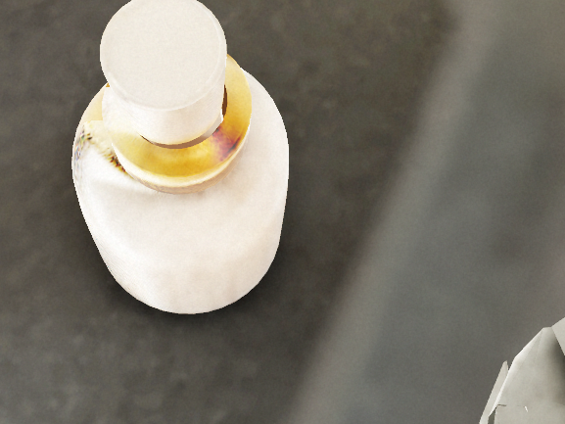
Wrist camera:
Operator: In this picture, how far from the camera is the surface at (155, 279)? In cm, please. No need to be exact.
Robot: Roughly 19 cm.
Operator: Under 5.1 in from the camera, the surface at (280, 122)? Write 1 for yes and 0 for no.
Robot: 0
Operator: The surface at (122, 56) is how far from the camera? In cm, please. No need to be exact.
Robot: 14 cm.
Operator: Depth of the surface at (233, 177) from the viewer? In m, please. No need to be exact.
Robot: Estimated at 0.17 m.
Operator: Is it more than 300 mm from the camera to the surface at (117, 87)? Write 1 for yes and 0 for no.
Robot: 0
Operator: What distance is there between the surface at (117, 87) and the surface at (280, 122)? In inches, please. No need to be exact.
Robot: ~2 in
